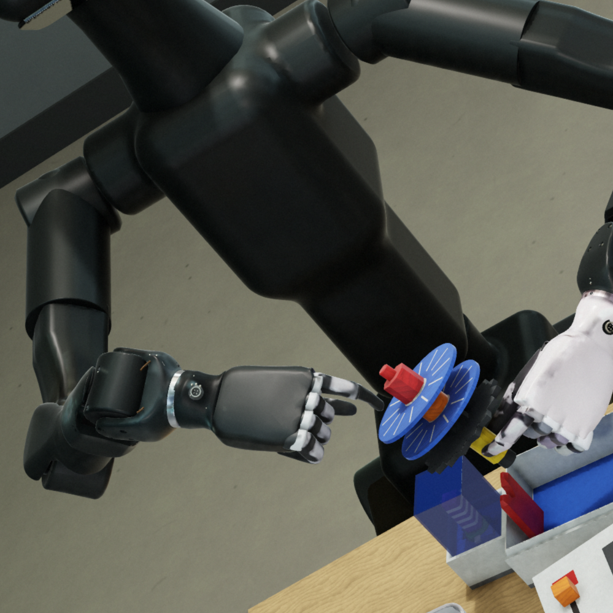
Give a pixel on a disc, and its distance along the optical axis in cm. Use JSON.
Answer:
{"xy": [399, 412], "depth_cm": 240.0}

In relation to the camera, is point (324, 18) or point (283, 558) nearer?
point (324, 18)

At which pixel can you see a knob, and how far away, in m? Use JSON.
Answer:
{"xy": [399, 383], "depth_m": 2.379}

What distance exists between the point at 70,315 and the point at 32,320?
49 millimetres

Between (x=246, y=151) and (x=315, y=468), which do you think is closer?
(x=246, y=151)

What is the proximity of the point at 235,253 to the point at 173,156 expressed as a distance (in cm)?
14.1

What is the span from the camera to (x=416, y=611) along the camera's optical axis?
2563 mm

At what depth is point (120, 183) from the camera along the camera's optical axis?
2.724 m

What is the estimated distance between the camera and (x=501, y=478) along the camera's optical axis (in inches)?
98.04

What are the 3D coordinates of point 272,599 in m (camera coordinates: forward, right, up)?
(2.725, -0.036, -0.313)

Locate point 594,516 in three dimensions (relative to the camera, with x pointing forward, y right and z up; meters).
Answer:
(2.410, 0.272, -0.199)

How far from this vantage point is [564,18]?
8.457 ft

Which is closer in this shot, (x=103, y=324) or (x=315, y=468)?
(x=103, y=324)

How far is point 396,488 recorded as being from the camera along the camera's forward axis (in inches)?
117.52

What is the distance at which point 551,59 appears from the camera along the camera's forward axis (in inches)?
100.90

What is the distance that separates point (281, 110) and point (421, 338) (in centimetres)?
34.5

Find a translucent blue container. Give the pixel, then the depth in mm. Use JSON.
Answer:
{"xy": [477, 518], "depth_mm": 2471}

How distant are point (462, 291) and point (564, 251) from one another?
20.5 cm

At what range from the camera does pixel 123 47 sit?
102.65 inches

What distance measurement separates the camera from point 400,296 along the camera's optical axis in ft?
9.214
